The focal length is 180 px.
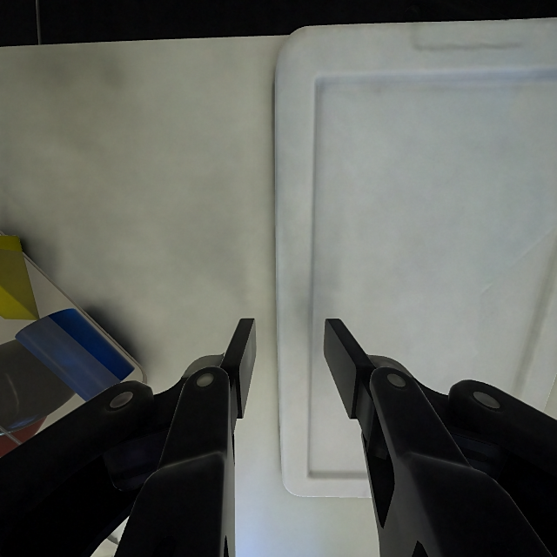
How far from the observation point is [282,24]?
2.270ft

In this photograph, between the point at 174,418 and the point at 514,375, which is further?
the point at 514,375

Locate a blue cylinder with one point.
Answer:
[110,358]

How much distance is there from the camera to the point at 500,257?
11.8cm

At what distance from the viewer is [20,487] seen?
0.029 metres

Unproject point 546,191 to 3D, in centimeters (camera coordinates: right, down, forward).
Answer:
(16.4, -5.3, 11.0)

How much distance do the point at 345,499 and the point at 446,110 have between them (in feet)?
1.060

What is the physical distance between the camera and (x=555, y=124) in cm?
10.2

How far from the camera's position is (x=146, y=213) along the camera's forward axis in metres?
0.123

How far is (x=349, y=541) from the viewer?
0.617ft

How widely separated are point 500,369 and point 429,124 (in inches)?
7.05

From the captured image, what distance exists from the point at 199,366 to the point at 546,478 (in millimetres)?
88

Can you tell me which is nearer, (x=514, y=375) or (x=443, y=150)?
(x=443, y=150)

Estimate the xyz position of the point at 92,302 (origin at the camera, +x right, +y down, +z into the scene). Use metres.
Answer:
(-0.142, 0.018, 0.137)

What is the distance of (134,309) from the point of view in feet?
0.452

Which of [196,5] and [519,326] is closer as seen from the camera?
[519,326]

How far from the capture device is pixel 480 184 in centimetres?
11.0

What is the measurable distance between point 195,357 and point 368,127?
0.648 ft
